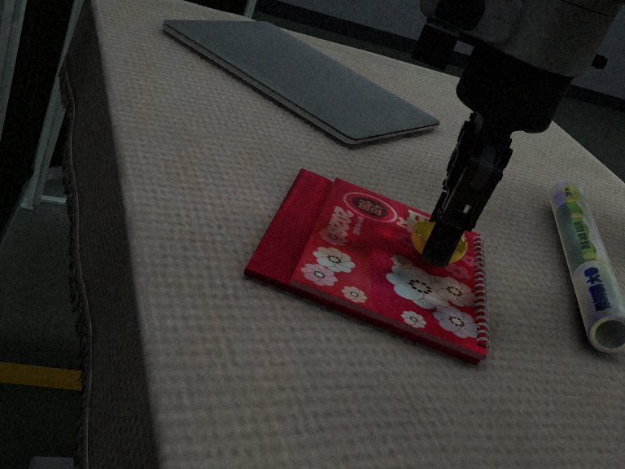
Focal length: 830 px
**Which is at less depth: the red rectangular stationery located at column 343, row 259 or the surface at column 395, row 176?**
The red rectangular stationery located at column 343, row 259

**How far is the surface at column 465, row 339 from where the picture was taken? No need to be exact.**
24 in

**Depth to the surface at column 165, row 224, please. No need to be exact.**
25 in

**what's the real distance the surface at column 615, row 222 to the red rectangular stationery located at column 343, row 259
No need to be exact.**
19 in

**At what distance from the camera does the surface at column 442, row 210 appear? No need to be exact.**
24 in

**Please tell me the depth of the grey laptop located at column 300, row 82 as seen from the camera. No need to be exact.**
39 in

